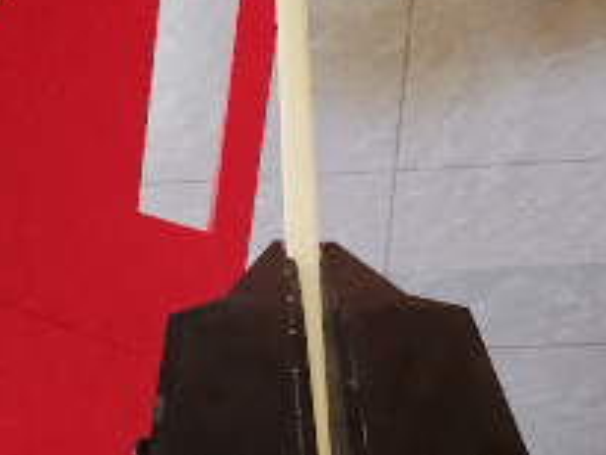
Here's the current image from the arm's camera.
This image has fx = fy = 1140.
- the spot at pixel (314, 447) vs the spot at pixel (104, 57) closest: spot at pixel (314, 447)
- the spot at pixel (492, 406) vs the spot at pixel (63, 22) closest: spot at pixel (492, 406)
- the spot at pixel (125, 10) vs the spot at pixel (406, 435) closest: spot at pixel (406, 435)
- the spot at pixel (39, 211) z distance from camera (cm): 55.8
- the spot at pixel (406, 435) to the spot at pixel (39, 211) dist (cm): 49.4
